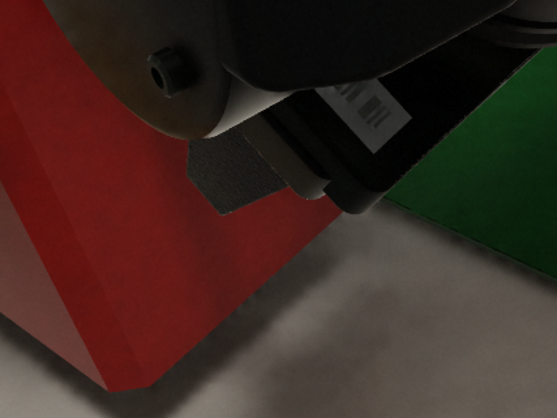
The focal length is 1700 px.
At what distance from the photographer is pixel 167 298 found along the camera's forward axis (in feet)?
1.462

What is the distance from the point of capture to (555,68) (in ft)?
1.779

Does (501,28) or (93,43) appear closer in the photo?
(93,43)

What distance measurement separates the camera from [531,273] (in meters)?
0.484

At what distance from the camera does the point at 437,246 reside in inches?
19.82

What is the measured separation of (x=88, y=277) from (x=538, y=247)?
0.446 feet

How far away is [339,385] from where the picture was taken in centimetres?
47.4

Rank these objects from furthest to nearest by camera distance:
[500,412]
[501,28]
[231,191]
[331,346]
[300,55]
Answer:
[331,346], [500,412], [231,191], [501,28], [300,55]

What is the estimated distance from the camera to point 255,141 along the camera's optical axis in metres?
0.277

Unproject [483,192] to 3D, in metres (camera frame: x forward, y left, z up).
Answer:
(0.509, -0.062, 0.005)

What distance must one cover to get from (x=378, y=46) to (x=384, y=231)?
0.369 meters

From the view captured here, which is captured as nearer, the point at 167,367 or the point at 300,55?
the point at 300,55

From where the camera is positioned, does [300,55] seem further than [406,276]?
No

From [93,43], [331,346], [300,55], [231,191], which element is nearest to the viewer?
[300,55]

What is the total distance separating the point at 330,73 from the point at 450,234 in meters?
0.361

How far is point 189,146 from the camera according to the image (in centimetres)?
32.9

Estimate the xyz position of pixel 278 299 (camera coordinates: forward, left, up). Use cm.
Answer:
(50.6, 0.0, -2.7)

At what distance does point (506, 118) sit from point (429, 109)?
0.270 m

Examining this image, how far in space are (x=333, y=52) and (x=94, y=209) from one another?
0.273 metres

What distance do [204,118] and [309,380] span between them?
1.051ft

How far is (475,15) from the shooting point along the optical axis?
15.2cm

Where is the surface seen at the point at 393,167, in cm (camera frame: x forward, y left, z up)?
(26.3, -1.8, 0.6)

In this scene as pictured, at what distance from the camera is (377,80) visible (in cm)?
26.4
